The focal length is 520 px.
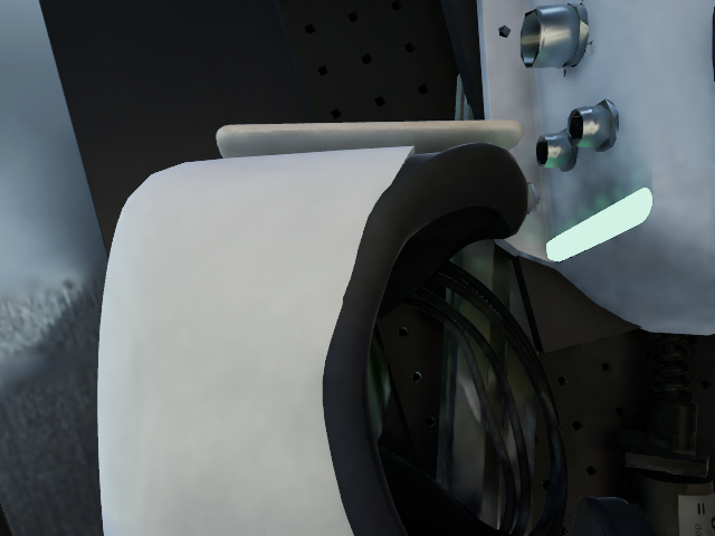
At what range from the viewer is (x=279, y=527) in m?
0.135

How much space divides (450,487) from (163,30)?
0.293m

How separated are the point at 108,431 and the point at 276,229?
7.0cm

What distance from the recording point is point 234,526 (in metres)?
0.133

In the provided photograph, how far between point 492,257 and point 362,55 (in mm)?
137

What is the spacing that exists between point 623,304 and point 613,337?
6.8cm

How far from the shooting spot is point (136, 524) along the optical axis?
13.4 centimetres

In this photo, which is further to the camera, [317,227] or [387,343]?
[387,343]

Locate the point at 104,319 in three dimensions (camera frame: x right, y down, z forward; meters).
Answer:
(-0.071, 0.014, 0.146)

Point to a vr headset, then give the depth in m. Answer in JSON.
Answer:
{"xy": [239, 248], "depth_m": 0.145}

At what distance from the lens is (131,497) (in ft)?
0.440

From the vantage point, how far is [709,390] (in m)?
0.290

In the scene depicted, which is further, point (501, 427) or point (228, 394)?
point (501, 427)

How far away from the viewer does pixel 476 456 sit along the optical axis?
0.245 metres

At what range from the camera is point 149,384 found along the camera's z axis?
0.445 ft

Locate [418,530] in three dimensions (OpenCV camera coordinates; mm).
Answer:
(25, 107, 213)

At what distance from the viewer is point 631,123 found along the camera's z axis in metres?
0.170

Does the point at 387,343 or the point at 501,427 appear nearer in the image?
the point at 501,427
